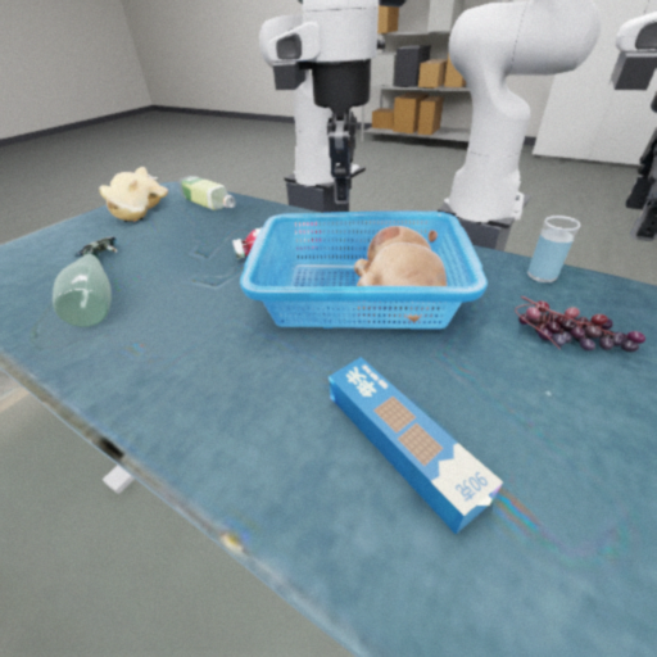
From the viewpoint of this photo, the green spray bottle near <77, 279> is 0.600 m away.
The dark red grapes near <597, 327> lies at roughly 0.532 m from the camera.
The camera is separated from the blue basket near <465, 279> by 0.547 m.
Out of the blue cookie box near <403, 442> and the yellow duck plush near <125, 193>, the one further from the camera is the yellow duck plush.
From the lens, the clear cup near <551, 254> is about 0.639 m away.
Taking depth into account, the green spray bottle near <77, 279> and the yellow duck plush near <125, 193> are 0.411 m apart.
